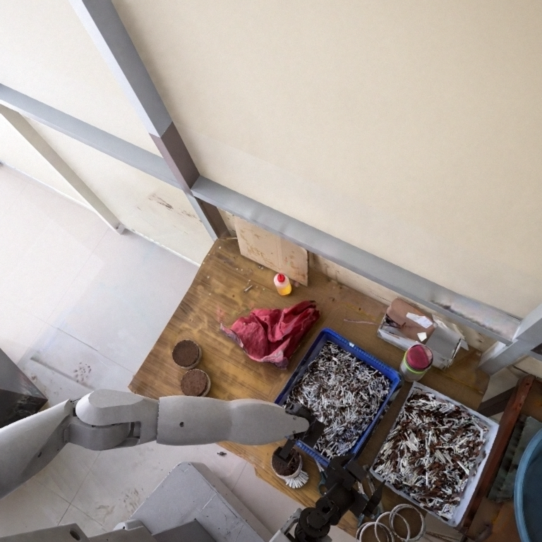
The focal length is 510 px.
Looking through the camera, the steel flask located at column 416, row 360 is about 1.3 m away.
A straight line from the spot at pixel column 457, row 11 to the red cloth located at column 263, row 343 would be 1.1 m long.
In camera coordinates, the blue rectangular tub located at column 322, row 335 has a depth of 1.4 m.
From the viewpoint of this photo, the red cloth located at column 263, row 343 is 1.5 m away.
Of the spot at pixel column 363, row 248 and the spot at pixel column 536, row 104, the shallower in depth is the spot at pixel column 536, row 104.
The camera's distance to the spot at pixel column 375, row 312 comes out to 1.5 m.
Along the optical axis, the spot at pixel column 418, row 428 lies beyond the spot at pixel column 35, row 30 by 0.2 m.
Comparing how far the spot at pixel column 260, row 464 and the spot at pixel column 457, row 11 are from the camera, the farther is the spot at pixel column 260, row 464.
